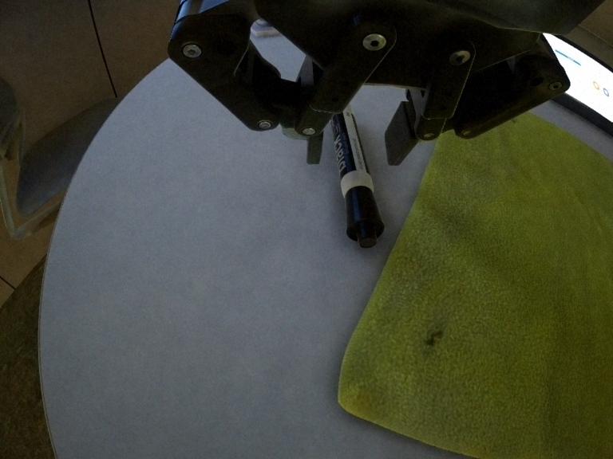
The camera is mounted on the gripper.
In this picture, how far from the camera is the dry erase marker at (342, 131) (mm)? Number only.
171
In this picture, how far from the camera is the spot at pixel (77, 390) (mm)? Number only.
86
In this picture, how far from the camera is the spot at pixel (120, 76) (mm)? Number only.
917
